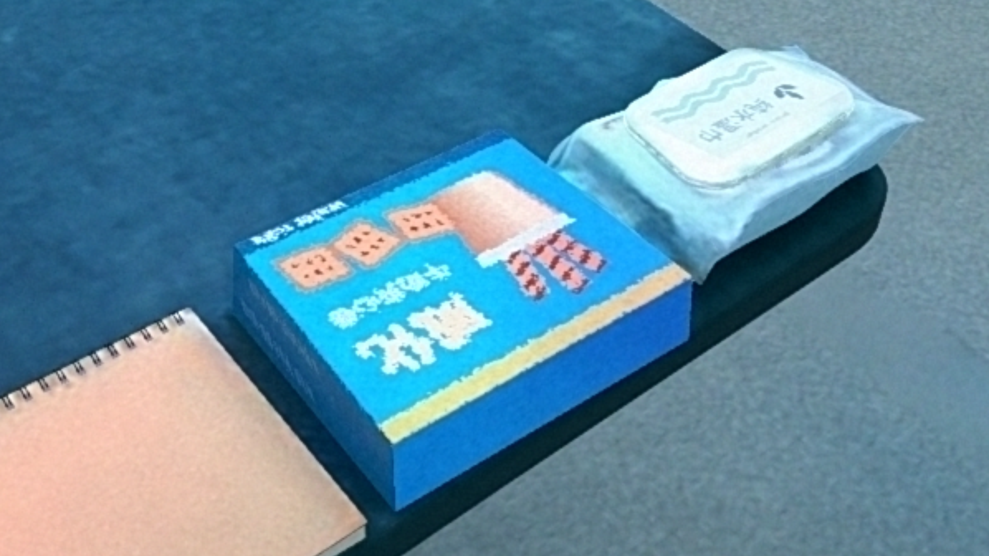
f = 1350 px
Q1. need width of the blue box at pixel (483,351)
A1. 170 mm

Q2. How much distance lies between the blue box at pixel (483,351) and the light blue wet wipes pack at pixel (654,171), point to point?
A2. 152 mm

